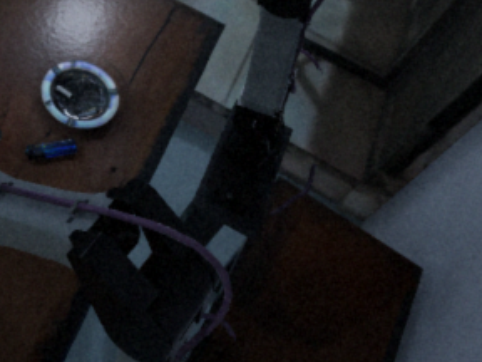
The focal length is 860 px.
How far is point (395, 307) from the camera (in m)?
1.618
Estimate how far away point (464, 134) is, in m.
1.881
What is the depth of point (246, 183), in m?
1.268
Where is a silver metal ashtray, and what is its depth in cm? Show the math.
Position in the image: (99, 96)
Edge pixels: (42, 94), (118, 94)
Size in the image = 118 - 42 = 76 px
Actual size ≈ 11.7 cm
Depth = focal length × actual size / size in the image = 860 × 11.7 / 76 = 132.4 cm
